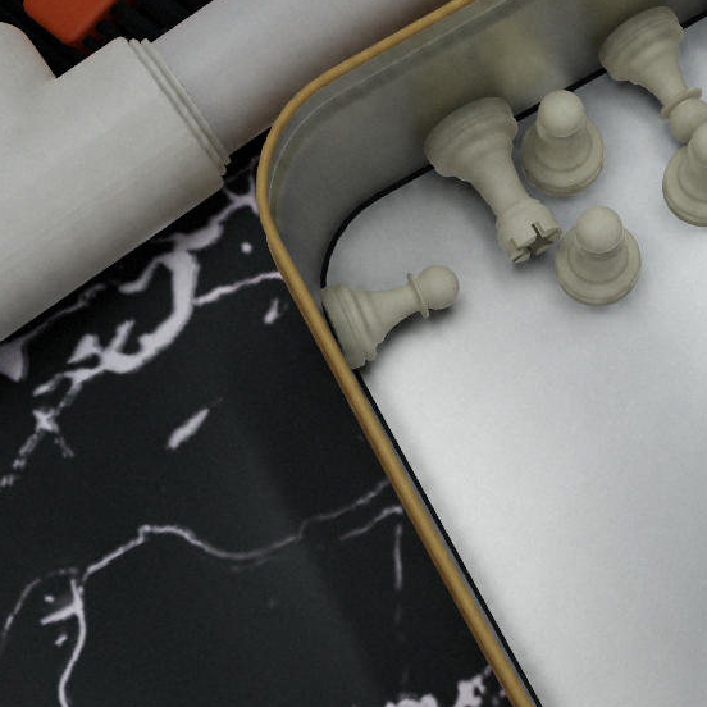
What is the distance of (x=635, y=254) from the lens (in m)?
0.27

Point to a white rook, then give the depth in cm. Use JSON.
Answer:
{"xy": [492, 172], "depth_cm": 26.9}

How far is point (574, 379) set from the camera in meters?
0.27

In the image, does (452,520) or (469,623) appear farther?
(452,520)

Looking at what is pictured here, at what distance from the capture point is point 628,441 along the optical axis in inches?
10.46

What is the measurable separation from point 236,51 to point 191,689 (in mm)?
118

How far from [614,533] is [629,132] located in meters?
0.08

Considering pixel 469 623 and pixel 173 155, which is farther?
pixel 173 155

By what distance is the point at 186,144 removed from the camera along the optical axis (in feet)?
0.88

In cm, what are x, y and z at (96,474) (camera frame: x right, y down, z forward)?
(-5.0, 2.4, 28.5)

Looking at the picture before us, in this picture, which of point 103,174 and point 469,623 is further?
point 103,174

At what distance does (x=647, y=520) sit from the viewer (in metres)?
0.26

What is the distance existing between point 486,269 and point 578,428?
0.04 m

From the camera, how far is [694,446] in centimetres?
26.4

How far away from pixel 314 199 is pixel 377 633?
0.08 metres

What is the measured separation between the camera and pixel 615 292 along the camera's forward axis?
268 mm

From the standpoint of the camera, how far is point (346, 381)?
221mm

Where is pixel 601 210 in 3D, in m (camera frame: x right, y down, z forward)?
(0.043, -0.025, 0.252)
